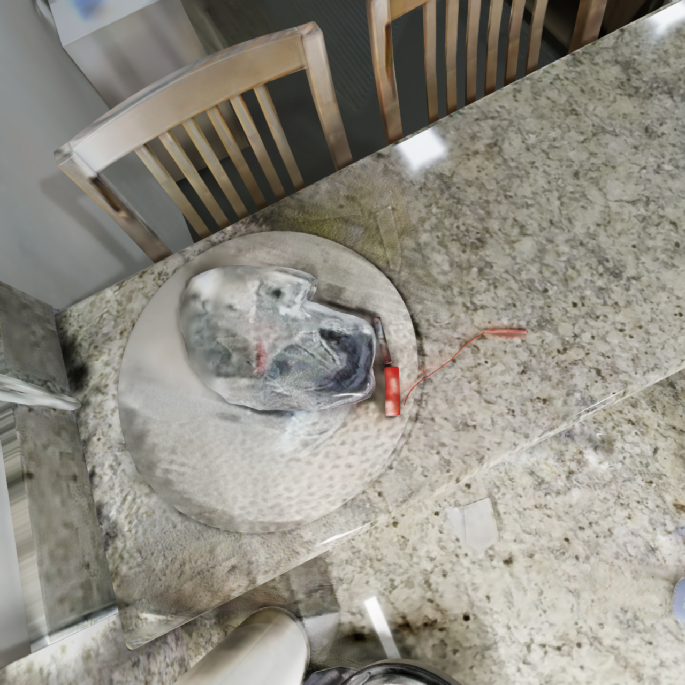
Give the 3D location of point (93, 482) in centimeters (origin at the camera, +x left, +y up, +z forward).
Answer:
(33.8, -19.0, 55.3)

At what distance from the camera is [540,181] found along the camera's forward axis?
0.595 m

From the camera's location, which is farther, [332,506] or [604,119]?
[604,119]

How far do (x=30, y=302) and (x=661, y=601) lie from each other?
959 mm

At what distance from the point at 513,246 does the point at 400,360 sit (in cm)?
22.9

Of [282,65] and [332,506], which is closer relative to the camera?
[332,506]

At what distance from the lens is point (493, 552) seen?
0.560 metres

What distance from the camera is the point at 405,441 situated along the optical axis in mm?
510

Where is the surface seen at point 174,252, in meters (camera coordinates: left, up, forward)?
(0.636, 0.342, 1.545)

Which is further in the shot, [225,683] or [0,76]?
[0,76]

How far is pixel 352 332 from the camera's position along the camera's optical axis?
52.6 centimetres

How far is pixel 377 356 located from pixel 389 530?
0.257 metres

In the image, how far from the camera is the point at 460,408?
0.513m

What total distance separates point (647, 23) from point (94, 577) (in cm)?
112.9

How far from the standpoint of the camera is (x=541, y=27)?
803 mm

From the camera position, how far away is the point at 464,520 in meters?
0.575

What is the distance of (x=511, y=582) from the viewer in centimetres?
54.6
